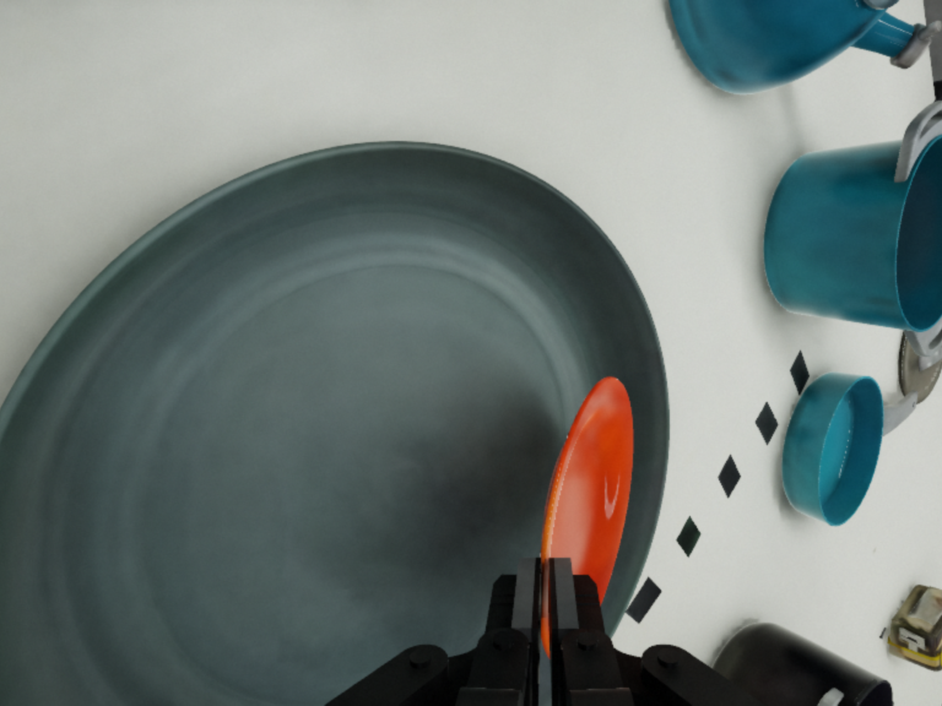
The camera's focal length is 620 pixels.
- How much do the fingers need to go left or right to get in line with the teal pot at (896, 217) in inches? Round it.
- 7 in right to line up with the teal pot at (896, 217).
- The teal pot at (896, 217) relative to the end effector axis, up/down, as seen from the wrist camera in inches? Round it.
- Approximately 4 in up.
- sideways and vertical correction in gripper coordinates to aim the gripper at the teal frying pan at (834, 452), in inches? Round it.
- In the end effector's frame, pointing the fingers straight at the teal frying pan at (834, 452) calls for a shift of 9 in right and 3 in down.
